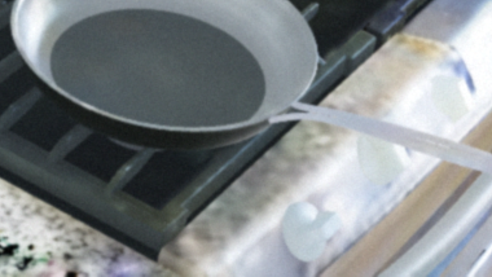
Find the distance between the stove knob at (x=313, y=223) and the frying pan at (x=222, y=60). No need to be exact. Tell me briefly. -> Just about 0.2 m.
Is the breadth of the stove knob at (x=313, y=223) smaller than 0.074 m? Yes or no? -> yes
